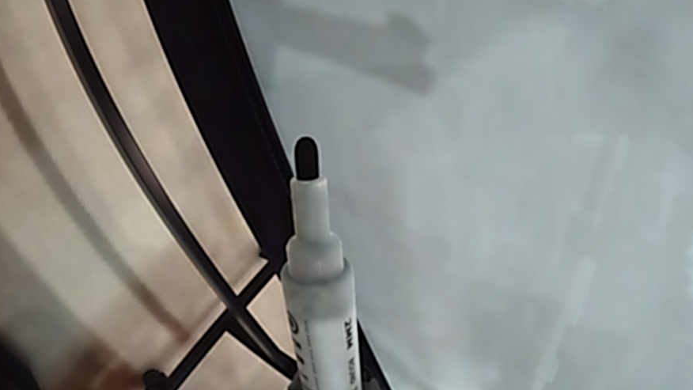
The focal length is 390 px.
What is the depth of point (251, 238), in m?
0.989
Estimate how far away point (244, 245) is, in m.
0.976
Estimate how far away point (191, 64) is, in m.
0.141
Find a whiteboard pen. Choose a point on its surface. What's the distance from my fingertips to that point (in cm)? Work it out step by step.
Where the fingertips would meet: at (337, 385), depth: about 10.5 cm
Whiteboard pen: at (327, 386), depth: about 8.2 cm
Forward = object depth - fingertip depth = 8.2 - 10.5 = -2.3 cm
Right of the fingertips: about 0.2 cm
Down from the fingertips: about -0.9 cm
Distance = sqrt(forward^2 + right^2 + down^2) = sqrt((-2.3)^2 + 0.2^2 + (-0.9)^2) = 2.5 cm
